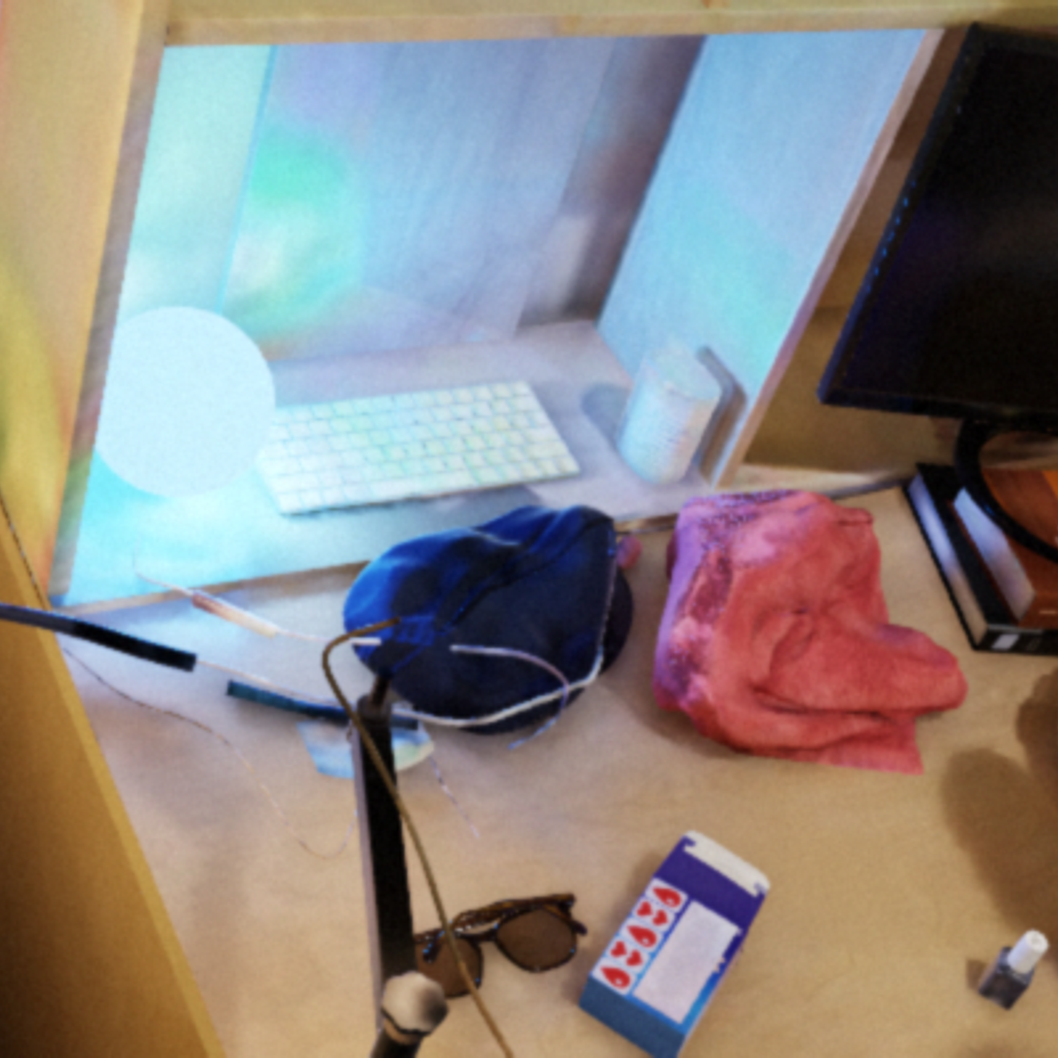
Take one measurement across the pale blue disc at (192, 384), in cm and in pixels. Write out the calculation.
Actual size ≈ 14.0 cm
Opposite edges: (172, 497), (205, 312)
Size in pixels = √((205 - 172)² + (497 - 312)²) = 188 px
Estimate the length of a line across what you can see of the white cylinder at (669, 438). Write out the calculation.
Actual size ≈ 6.9 cm
Opposite edges: (622, 418), (695, 450)
Size in pixels = √((695 - 622)² + (450 - 418)²) = 80 px
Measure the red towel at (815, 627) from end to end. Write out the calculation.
Actual size ≈ 19.9 cm
Opposite edges: (800, 761), (830, 503)
Size in pixels = √((830 - 800)² + (761 - 503)²) = 260 px
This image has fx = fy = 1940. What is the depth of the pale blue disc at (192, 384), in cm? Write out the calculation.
Depth = focal length · actual size / size in pixels = 1940 · 14.0 / 188 = 144.5 cm
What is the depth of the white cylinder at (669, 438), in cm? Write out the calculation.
Depth = focal length · actual size / size in pixels = 1940 · 6.9 / 80 = 167.3 cm
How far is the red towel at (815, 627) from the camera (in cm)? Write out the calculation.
Depth = focal length · actual size / size in pixels = 1940 · 19.9 / 260 = 148.5 cm
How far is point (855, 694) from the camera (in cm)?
146.2
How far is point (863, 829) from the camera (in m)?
1.448
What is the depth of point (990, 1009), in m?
1.354
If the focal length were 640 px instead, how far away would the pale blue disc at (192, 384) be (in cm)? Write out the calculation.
Depth = focal length · actual size / size in pixels = 640 · 14.0 / 188 = 47.7 cm
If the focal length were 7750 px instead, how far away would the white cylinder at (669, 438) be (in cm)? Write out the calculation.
Depth = focal length · actual size / size in pixels = 7750 · 6.9 / 80 = 668.4 cm
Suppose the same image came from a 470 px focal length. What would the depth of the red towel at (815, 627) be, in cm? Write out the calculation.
Depth = focal length · actual size / size in pixels = 470 · 19.9 / 260 = 36.0 cm
